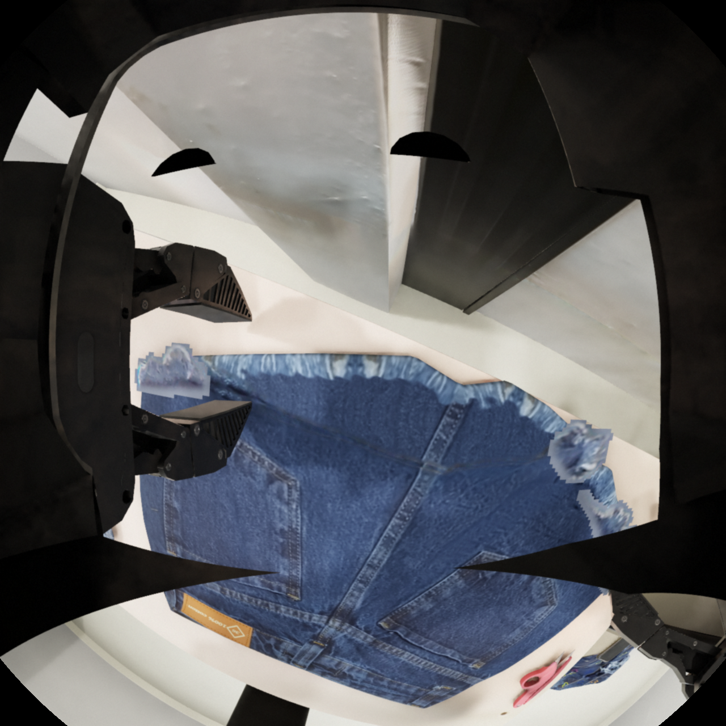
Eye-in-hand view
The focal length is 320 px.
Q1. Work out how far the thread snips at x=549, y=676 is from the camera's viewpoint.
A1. 187 millimetres

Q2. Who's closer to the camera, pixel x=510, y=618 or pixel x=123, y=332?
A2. Pixel x=123, y=332

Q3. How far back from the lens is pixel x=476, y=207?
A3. 380 millimetres

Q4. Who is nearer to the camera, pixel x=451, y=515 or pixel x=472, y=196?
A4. Pixel x=451, y=515

